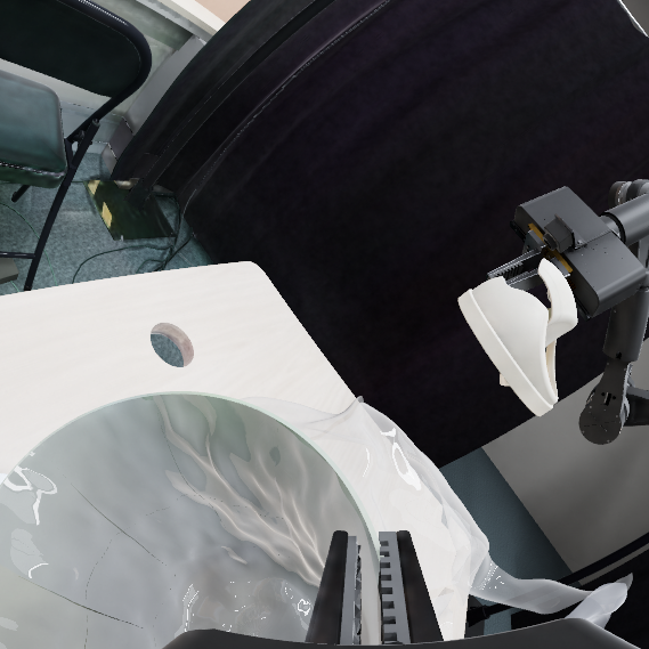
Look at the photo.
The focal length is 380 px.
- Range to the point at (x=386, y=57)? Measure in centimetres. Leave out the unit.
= 118.6
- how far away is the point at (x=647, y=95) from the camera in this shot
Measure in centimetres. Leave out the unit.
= 88.8
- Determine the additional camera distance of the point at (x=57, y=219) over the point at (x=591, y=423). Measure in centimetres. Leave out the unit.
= 55.8
